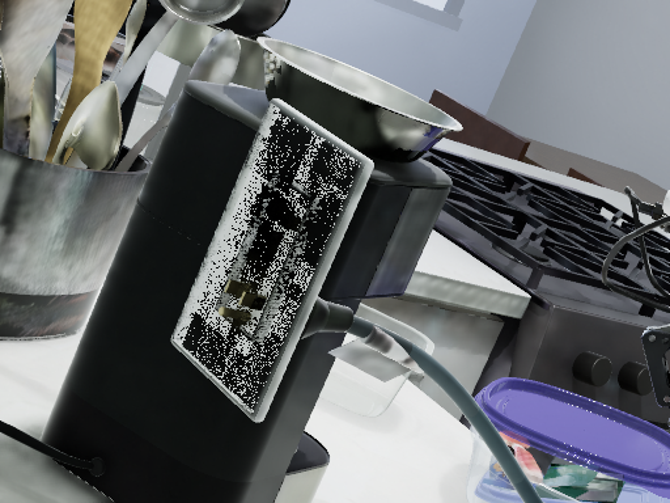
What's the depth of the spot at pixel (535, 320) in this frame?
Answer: about 2205 mm
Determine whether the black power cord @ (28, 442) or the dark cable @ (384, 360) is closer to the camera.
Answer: the dark cable
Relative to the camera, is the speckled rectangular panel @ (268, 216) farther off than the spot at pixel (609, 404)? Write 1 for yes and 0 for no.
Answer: 0
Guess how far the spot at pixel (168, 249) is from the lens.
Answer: about 1041 mm
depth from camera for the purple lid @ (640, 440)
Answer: about 1383 mm
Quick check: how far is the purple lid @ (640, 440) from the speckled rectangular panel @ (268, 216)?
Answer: about 708 mm
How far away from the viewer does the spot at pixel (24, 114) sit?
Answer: about 1216 mm
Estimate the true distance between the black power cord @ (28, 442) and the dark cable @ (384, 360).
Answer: about 333 mm
